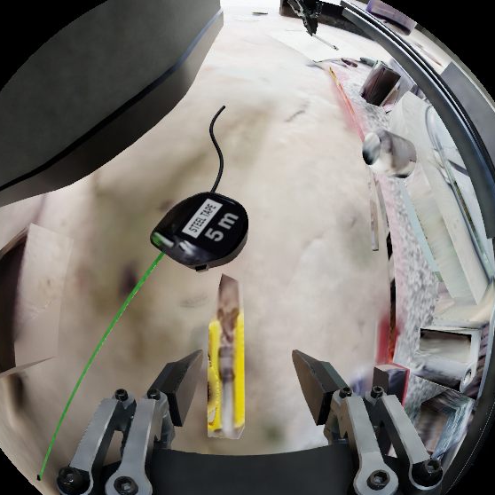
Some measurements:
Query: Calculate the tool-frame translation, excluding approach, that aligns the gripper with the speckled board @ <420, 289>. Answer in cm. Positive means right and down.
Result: 20.9, -2.9
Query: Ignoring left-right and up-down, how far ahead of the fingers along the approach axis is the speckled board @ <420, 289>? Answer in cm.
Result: 5.5
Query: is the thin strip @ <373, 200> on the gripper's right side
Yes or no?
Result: yes
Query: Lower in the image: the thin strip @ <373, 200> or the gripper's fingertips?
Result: the gripper's fingertips
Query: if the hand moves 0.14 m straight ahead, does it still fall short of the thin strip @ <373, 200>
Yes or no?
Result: no
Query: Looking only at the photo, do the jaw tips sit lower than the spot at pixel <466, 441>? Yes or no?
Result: no
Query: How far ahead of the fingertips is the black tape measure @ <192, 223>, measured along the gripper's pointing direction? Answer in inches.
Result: 1.6
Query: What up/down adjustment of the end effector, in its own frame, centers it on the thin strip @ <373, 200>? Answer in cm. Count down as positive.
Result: -13.2
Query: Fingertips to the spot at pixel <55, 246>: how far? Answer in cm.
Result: 24.2
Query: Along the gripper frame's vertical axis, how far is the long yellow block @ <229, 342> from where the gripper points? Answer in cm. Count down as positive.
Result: 1.2
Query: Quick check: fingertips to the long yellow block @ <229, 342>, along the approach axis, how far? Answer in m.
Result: 0.046
